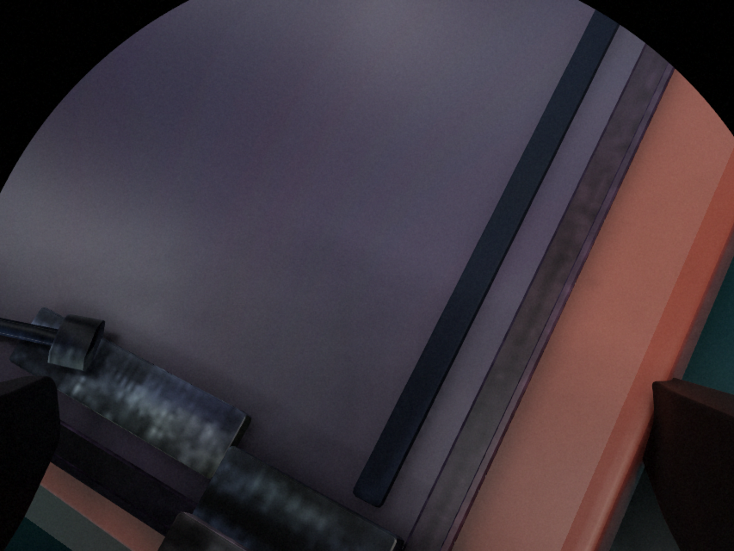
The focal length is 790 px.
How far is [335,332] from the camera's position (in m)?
0.13

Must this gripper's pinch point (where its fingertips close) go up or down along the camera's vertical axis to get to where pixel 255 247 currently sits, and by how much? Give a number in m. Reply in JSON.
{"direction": "up", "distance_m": 0.026}

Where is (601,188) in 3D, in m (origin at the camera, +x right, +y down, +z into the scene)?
(0.037, -0.014, 0.124)

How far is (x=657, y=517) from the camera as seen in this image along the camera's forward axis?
0.468ft

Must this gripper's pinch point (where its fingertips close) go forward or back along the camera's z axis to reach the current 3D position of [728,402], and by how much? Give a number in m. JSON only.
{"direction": "back", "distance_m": 0.023}

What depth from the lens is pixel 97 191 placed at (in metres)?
0.16

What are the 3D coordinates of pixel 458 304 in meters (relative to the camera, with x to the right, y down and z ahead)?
(0.014, 0.004, 0.124)

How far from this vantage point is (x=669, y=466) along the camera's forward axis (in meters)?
0.11

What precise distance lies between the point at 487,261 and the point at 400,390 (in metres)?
0.02

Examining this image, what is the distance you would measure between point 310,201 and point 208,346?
31 mm

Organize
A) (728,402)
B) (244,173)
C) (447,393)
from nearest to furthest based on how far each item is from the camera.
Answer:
(728,402), (447,393), (244,173)

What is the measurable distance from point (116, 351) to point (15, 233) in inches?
1.62

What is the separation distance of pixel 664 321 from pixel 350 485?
5.2cm

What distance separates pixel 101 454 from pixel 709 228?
0.342 feet

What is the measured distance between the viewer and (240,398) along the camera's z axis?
130 millimetres

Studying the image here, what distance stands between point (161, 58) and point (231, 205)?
43mm

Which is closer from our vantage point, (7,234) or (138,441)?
(138,441)

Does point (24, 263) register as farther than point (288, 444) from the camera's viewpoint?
Yes

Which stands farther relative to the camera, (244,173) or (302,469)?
(244,173)

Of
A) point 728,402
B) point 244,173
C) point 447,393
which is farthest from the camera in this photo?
point 244,173

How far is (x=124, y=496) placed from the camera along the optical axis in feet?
0.42

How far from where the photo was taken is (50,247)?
15.7cm

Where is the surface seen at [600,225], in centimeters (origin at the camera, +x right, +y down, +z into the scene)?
(3.6, -0.8, 12.2)

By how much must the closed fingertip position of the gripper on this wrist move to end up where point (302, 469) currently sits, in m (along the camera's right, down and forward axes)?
(-0.006, 0.009, 0.001)

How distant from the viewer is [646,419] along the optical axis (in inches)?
4.38

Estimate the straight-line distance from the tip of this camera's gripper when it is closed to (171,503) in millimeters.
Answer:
32

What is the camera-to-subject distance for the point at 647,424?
0.364ft
